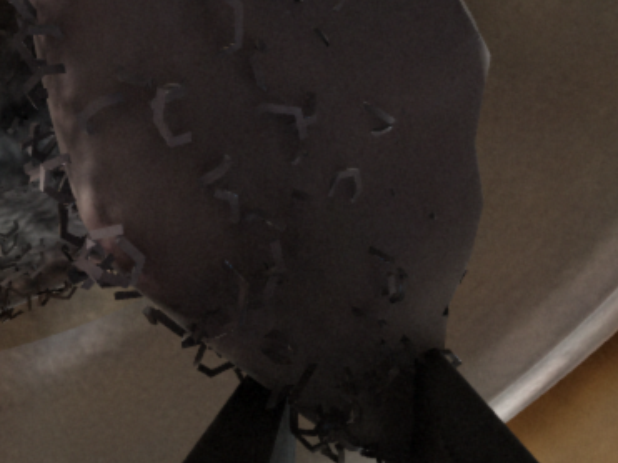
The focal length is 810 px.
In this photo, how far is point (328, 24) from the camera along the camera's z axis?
0.076 meters

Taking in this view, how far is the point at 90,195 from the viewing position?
61 millimetres

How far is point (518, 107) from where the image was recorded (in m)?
0.145

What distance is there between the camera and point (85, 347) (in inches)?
7.08

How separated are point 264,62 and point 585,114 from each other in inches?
3.43

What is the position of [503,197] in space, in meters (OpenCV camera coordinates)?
(0.036, -0.006, 0.151)

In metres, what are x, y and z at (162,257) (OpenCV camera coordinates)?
(-0.011, 0.002, 0.060)

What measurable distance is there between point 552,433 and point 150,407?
0.086 meters

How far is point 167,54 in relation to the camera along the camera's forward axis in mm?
60

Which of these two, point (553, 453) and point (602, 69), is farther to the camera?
point (553, 453)

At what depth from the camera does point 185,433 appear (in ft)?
0.576

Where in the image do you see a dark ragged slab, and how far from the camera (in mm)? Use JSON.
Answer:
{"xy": [315, 60], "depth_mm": 72}

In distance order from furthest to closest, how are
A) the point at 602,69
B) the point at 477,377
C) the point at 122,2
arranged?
the point at 477,377
the point at 602,69
the point at 122,2

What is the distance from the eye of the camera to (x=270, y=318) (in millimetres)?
67

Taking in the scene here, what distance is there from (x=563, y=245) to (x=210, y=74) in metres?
0.099

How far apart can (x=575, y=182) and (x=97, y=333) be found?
106 millimetres

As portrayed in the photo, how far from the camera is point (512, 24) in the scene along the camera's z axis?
5.52 inches

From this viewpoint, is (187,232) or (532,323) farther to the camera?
(532,323)
